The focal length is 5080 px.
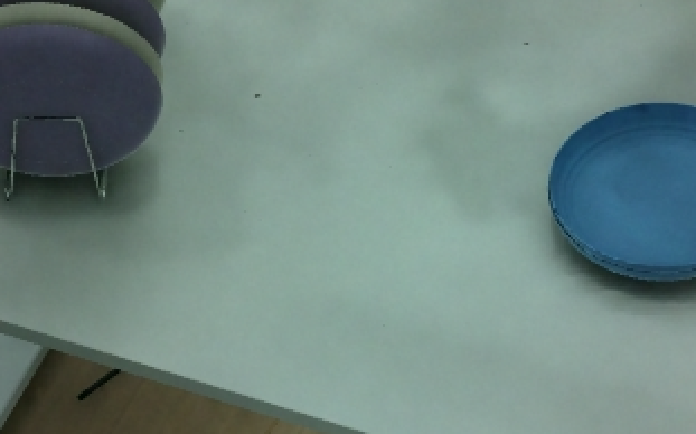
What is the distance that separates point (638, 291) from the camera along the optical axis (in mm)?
4430

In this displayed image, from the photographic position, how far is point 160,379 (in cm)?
438.9

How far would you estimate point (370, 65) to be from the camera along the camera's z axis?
462.4 centimetres

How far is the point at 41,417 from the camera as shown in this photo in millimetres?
5334

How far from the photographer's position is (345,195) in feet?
14.812

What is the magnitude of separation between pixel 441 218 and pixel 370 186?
74 mm

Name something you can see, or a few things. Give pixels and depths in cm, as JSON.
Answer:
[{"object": "purple plate", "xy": [50, 72], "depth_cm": 439.1}]

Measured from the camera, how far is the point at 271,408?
4.354 meters

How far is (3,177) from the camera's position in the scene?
453.8cm

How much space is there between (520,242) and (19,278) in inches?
17.37

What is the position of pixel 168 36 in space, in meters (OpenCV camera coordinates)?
(-0.164, -0.165, 4.654)

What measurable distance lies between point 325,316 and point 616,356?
25.6 cm

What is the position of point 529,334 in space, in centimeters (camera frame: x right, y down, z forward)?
(15.7, 10.2, 439.8)

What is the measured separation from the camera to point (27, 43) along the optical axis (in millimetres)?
4378

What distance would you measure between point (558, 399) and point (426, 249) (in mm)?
208
